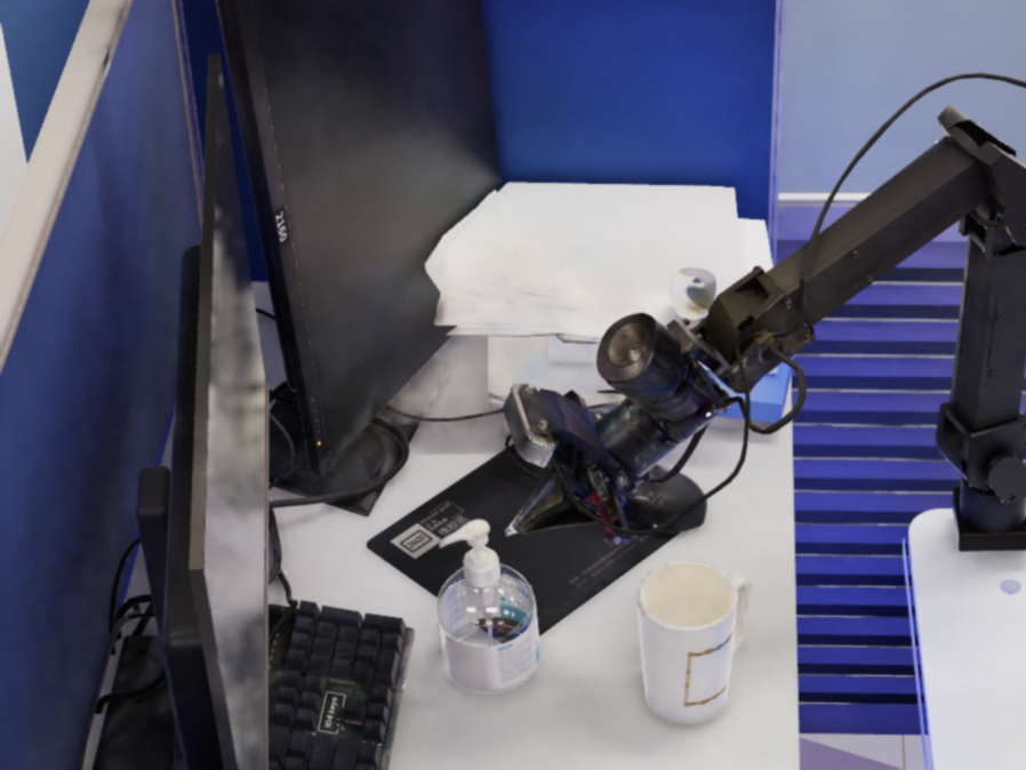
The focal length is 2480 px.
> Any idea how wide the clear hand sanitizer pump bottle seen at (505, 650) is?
0.3 ft
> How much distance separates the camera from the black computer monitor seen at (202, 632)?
5.2 ft
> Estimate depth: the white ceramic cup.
6.9 ft
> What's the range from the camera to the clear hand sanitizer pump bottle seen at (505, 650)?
6.9 ft
